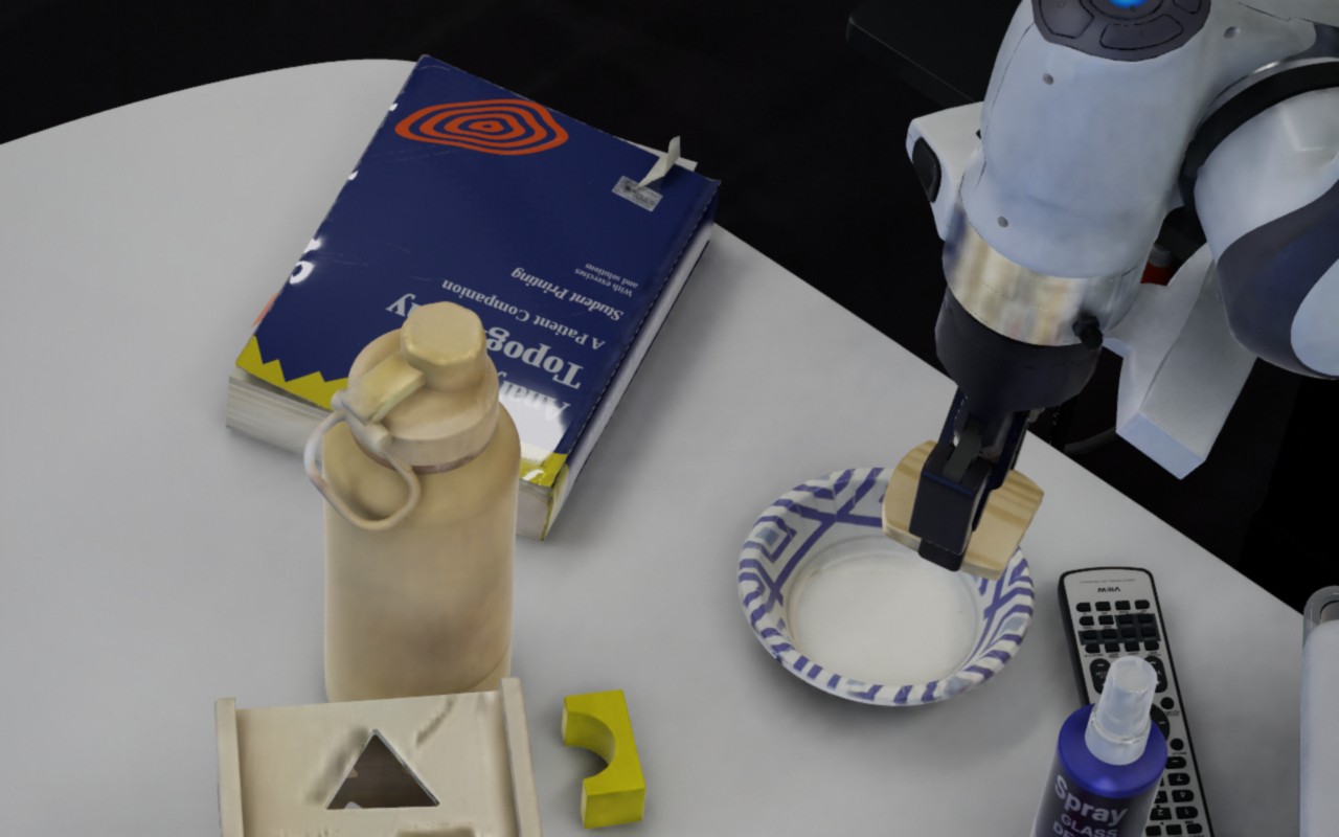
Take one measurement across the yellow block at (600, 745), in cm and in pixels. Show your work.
True size ≈ 6.6 cm
Opposite edges: (588, 693), (618, 824)
Size in the image = √((618 − 588)² + (824 − 693)²) = 134 px
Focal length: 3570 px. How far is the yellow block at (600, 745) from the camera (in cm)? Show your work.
Distance = focal length × true size / size in the image = 3570 × 6.6 / 134 = 175.8 cm
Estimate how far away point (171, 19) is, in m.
3.163
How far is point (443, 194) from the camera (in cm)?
193.5
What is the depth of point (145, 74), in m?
3.117
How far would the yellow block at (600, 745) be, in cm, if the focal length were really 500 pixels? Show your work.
Distance = focal length × true size / size in the image = 500 × 6.6 / 134 = 24.6 cm
